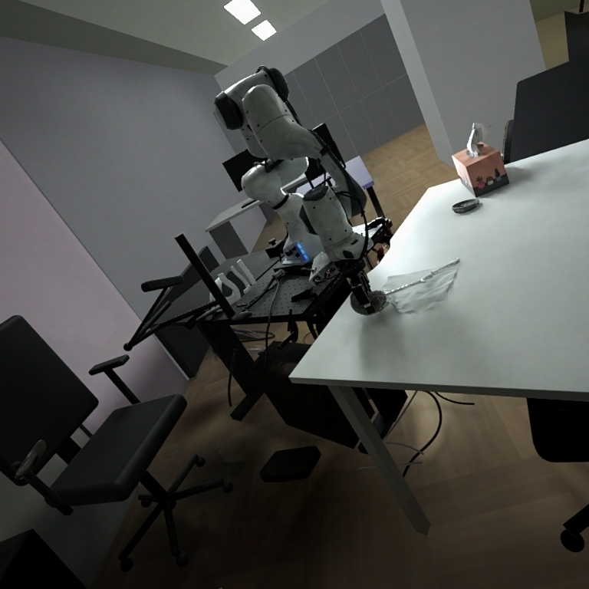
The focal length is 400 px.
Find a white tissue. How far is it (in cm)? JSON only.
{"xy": [472, 145], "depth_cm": 141.2}
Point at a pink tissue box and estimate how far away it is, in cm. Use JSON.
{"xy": [470, 166], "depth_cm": 139.4}
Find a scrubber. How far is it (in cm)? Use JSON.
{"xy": [377, 299], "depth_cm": 106.8}
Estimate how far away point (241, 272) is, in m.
2.073
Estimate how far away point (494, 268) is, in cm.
100.7
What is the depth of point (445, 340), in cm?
86.9
